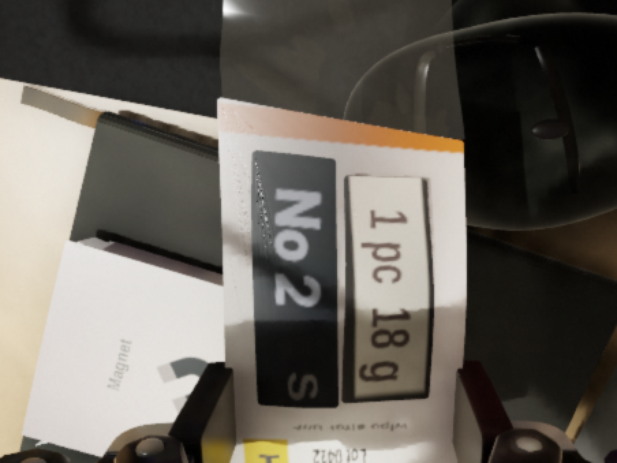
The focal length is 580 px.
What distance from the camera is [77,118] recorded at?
233 millimetres

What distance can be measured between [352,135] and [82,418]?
0.170 m

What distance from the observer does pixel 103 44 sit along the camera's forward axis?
0.224 metres

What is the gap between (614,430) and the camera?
221 millimetres

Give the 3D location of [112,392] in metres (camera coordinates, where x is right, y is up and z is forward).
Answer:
(-0.074, -0.061, 0.230)

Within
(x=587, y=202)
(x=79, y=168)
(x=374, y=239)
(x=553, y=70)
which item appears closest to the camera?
(x=374, y=239)

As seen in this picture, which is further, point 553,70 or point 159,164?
point 159,164

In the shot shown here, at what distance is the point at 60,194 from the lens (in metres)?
0.243

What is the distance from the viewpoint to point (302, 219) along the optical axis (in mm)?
136

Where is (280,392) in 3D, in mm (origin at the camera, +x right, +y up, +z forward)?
(-7, -40, 144)

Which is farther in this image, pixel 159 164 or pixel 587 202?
pixel 159 164

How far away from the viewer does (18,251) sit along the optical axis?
0.251 metres

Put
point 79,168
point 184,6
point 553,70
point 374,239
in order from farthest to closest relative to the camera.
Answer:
point 79,168, point 184,6, point 553,70, point 374,239

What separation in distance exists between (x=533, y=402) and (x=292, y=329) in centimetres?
13.5

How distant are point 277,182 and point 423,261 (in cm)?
3.9

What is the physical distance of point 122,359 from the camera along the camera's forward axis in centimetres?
22.6

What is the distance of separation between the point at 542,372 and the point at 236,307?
141 millimetres

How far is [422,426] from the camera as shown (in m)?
0.147

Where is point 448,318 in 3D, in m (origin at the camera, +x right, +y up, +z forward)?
(0.034, -0.021, 0.140)

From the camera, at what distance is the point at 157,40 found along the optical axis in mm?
221

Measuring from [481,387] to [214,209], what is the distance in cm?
12.6

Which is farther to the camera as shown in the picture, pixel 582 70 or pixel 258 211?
pixel 582 70

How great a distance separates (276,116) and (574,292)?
0.146 metres
